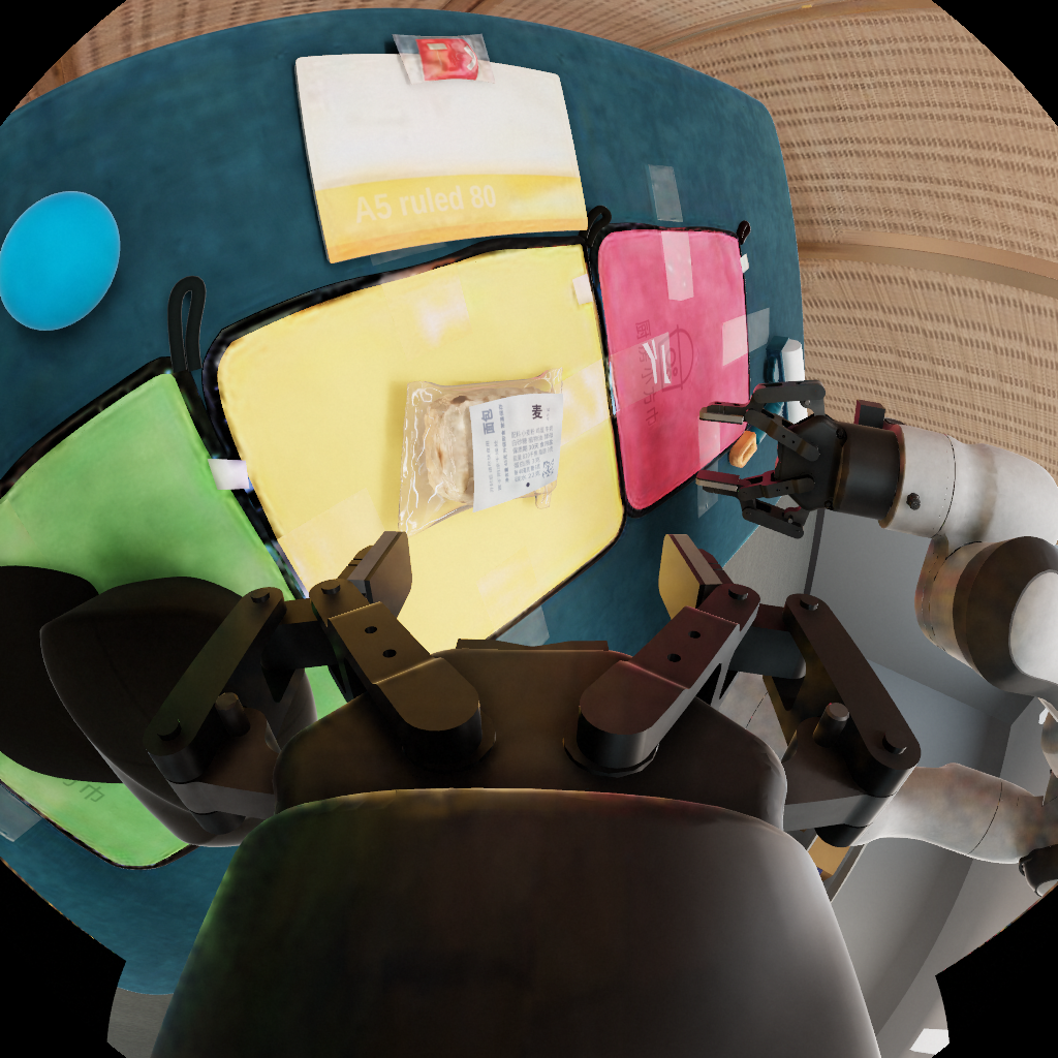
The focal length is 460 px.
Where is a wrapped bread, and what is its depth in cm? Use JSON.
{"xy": [490, 425], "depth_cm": 26.3}
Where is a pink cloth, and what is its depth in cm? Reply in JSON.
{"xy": [664, 278], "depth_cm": 38.6}
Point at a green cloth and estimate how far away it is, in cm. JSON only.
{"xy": [136, 452], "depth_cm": 17.4}
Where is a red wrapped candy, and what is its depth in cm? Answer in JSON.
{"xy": [463, 51], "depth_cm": 18.0}
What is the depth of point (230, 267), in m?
0.178
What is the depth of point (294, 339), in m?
0.213
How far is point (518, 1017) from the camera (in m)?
0.014
